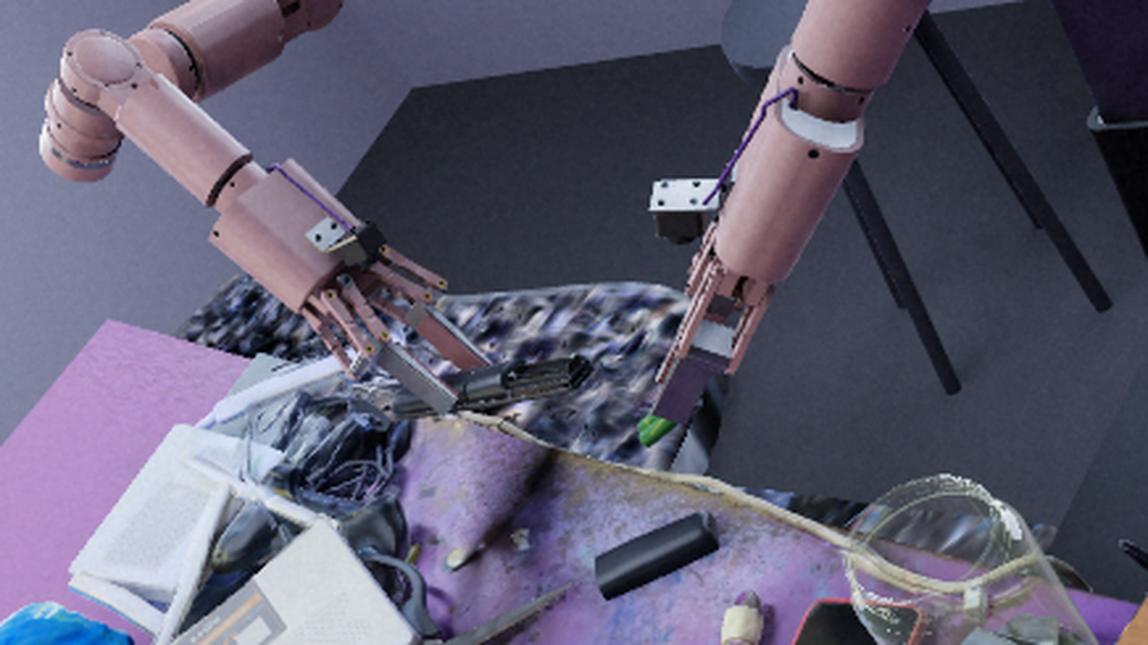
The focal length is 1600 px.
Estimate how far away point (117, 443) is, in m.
1.678
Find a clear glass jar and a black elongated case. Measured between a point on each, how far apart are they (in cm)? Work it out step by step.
Clear glass jar: pixel (957, 593), depth: about 73.5 cm
Black elongated case: pixel (635, 559), depth: about 107.5 cm
Offset across the image: about 10.2 cm
Depth offset = 107.5 - 73.5 = 34.0 cm
Distance = sqrt(offset across the image^2 + depth offset^2) = sqrt(10.2^2 + 34.0^2) = 35.5 cm
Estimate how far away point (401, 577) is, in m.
1.229
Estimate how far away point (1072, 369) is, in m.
2.410
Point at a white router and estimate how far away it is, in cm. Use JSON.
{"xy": [290, 625], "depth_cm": 117.6}
